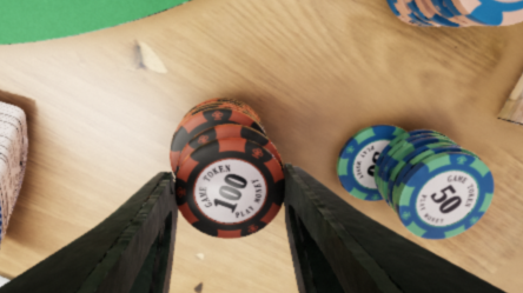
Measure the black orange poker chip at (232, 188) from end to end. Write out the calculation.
True span ≈ 3.9 cm
Opposite edges: (174, 188), (284, 188)
Apparent span = 284 - 174 = 110 px
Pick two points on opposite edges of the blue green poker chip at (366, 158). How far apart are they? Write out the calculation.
True span ≈ 3.7 cm
Opposite edges: (354, 196), (378, 124)
Apparent span = √((378 - 354)² + (196 - 124)²) = 76 px
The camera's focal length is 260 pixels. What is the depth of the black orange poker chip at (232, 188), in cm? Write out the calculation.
Distance from the camera = focal length × true span / apparent span = 260 × 3.9 / 110 = 9.2 cm
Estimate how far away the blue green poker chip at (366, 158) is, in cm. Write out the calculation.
Distance from the camera = focal length × true span / apparent span = 260 × 3.7 / 76 = 12.7 cm
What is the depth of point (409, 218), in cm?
10.7
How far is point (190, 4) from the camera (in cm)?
10.6
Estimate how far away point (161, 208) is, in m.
0.074
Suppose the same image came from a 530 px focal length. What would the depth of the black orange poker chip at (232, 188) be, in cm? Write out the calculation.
Distance from the camera = focal length × true span / apparent span = 530 × 3.9 / 110 = 18.8 cm
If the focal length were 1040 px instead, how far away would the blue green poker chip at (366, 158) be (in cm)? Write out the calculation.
Distance from the camera = focal length × true span / apparent span = 1040 × 3.7 / 76 = 50.6 cm
